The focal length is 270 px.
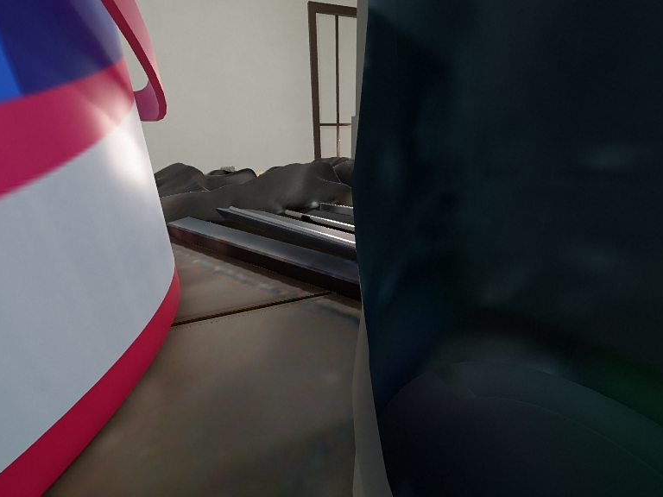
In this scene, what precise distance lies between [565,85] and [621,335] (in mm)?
44

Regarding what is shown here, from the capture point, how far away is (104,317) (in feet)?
0.176

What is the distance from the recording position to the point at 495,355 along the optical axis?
2.27 inches

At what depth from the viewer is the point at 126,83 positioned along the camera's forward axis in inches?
2.71

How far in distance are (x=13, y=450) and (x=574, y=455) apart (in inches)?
3.42

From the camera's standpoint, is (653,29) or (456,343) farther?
(456,343)

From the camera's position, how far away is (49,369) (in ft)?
0.145

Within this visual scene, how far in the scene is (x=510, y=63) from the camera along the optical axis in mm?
34

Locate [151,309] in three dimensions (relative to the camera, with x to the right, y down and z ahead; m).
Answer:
(-0.045, 0.015, 0.069)

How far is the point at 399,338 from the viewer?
45mm

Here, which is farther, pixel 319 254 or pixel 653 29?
pixel 319 254

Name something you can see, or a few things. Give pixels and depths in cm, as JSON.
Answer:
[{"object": "large dark wrench", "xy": [301, 235], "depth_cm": 11.4}]

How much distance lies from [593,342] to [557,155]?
37 millimetres

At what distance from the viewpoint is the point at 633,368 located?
0.046 m

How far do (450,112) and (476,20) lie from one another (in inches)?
0.40

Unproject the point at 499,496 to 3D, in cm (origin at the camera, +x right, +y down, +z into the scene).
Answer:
(2.6, 3.7, 3.9)

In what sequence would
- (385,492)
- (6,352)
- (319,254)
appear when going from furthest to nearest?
(319,254) > (6,352) > (385,492)

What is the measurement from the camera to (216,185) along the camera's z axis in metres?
0.185
